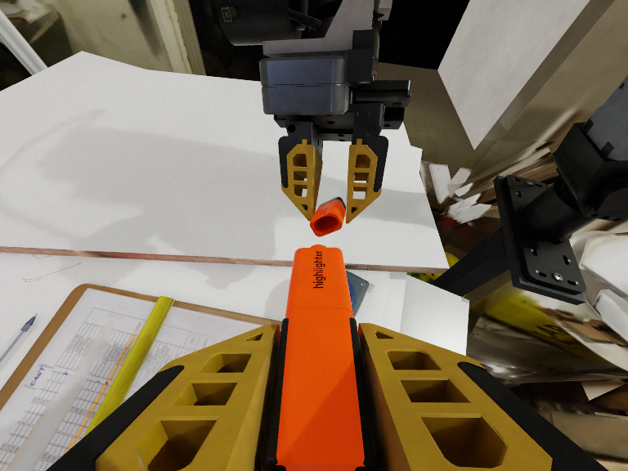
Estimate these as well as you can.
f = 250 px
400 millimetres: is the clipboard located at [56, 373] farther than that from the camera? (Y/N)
N

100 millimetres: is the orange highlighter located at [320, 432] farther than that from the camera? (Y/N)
N

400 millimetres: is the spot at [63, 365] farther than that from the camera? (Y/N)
N

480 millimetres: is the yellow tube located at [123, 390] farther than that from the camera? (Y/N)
N

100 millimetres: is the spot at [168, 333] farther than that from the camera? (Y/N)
Y

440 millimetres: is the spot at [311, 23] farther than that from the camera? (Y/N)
N

